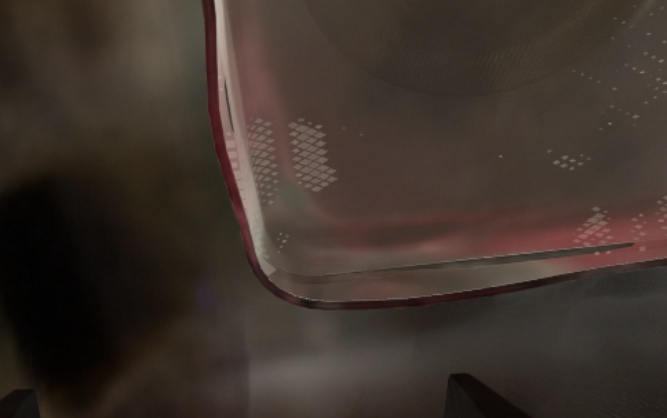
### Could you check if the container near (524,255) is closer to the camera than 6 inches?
No.

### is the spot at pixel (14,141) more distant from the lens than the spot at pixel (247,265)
No.

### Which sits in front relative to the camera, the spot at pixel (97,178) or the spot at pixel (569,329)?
spot at pixel (97,178)

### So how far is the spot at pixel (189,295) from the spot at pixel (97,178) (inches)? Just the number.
2.5

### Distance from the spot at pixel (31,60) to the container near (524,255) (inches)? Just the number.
7.1

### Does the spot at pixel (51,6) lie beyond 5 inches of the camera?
Yes.

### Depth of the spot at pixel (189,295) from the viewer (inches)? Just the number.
12.0

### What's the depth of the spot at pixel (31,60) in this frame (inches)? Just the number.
9.4

